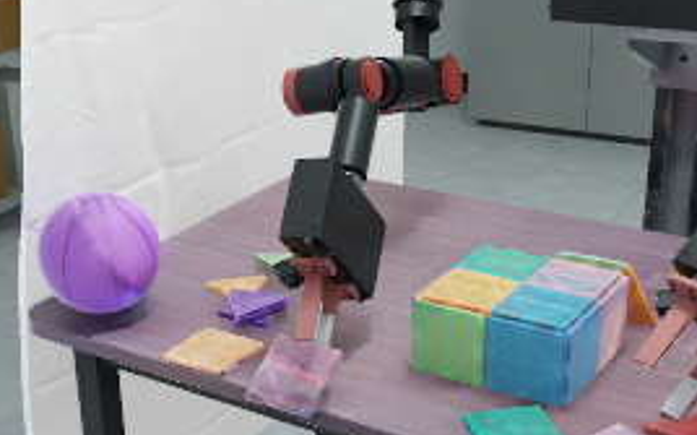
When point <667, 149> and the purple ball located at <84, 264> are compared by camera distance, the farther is point <667, 149>.
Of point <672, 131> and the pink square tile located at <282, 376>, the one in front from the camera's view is the pink square tile located at <282, 376>.
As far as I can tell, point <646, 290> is 1.38 m from the camera.
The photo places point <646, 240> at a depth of 1.52 m.
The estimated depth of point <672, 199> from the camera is 1.81 m.
